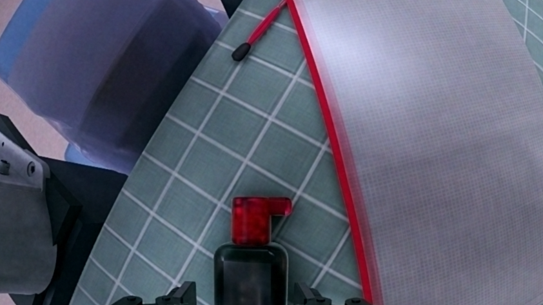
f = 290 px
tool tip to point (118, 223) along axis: 0.052 m
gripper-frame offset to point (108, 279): Left 0.130 m, down 0.013 m and forward 0.054 m
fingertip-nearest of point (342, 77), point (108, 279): Point (108, 279)
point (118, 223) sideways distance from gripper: Left 0.115 m
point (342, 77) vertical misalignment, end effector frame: Up 0.161 m
